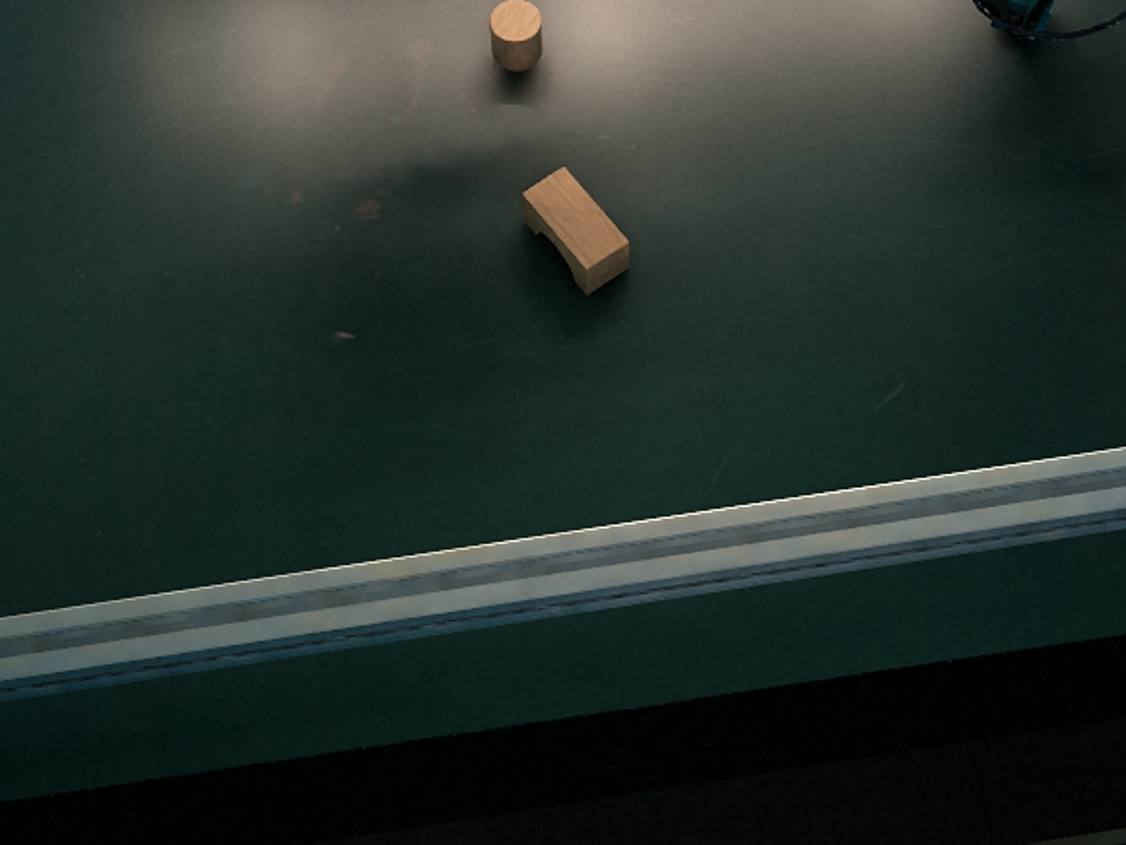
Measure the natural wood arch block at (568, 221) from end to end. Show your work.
Actual size ≈ 6.5 cm
Opposite edges: (537, 184), (615, 277)
Apparent size = √((615 − 537)² + (277 − 184)²) = 121 px
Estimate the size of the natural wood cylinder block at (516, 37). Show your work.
Actual size ≈ 3.9 cm
Opposite edges: (514, 0), (518, 69)
Apparent size = √((518 − 514)² + (69 − 0)²) = 69 px
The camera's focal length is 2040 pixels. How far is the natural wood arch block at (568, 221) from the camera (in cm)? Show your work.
Depth = focal length × actual size / apparent size = 2040 × 6.5 / 121 = 109.6 cm
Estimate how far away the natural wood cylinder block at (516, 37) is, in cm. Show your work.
Depth = focal length × actual size / apparent size = 2040 × 3.9 / 69 = 115.3 cm
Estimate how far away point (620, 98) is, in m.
1.153
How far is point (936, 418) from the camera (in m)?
1.054
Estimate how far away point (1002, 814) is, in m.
1.702
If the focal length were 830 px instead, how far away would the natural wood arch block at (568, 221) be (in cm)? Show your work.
Depth = focal length × actual size / apparent size = 830 × 6.5 / 121 = 44.6 cm
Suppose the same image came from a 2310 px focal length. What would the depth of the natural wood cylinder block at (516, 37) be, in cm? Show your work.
Depth = focal length × actual size / apparent size = 2310 × 3.9 / 69 = 130.6 cm
